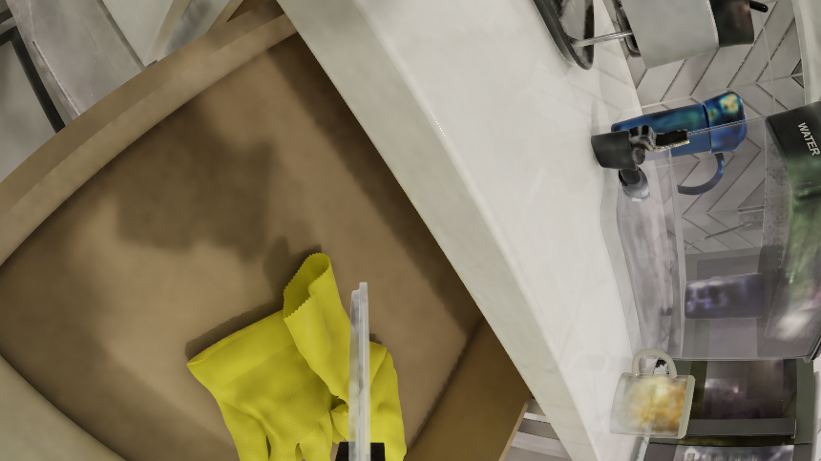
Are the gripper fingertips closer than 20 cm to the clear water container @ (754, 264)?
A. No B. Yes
A. No
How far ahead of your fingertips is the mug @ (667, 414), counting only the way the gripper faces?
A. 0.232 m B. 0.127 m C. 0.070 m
B. 0.127 m
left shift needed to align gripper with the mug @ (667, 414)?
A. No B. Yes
A. No
